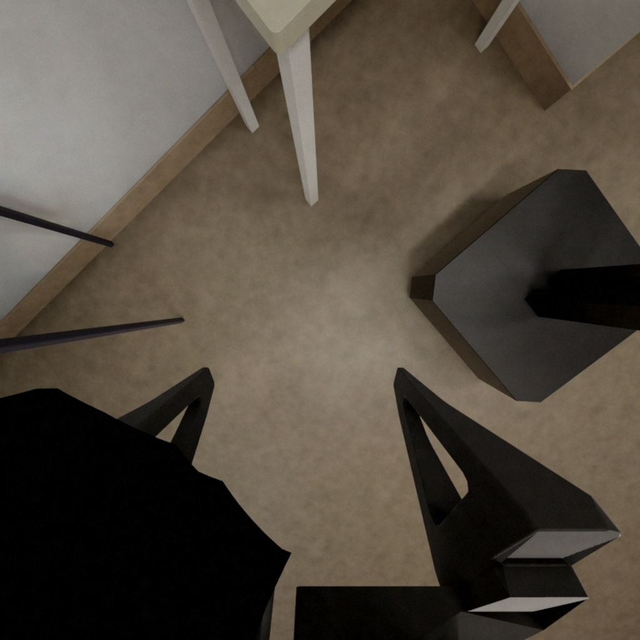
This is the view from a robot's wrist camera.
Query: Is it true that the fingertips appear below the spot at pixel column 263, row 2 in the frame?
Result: Yes
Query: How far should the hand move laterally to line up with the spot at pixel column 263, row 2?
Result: Left: 54 millimeters
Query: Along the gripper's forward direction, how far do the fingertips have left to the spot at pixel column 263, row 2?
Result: Approx. 327 millimeters
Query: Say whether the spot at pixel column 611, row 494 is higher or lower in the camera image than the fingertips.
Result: Lower
